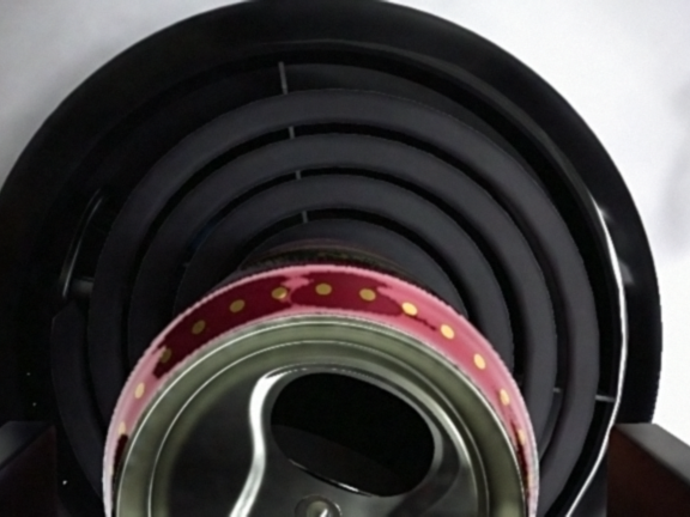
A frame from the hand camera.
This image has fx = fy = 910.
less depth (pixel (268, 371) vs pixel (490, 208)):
Pixel (268, 371)
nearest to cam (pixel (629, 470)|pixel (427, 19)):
Pixel (629, 470)
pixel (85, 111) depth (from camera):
9 inches
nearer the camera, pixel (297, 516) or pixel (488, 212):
Pixel (297, 516)
